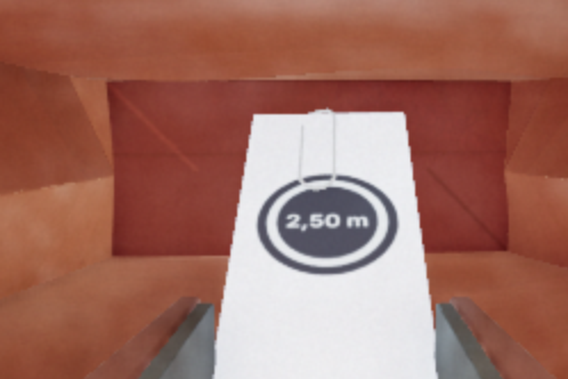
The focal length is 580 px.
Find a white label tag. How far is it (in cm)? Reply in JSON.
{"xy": [288, 309], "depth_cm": 12.9}
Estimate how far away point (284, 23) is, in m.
0.20
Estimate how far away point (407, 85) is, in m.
0.34
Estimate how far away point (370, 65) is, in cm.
27.8
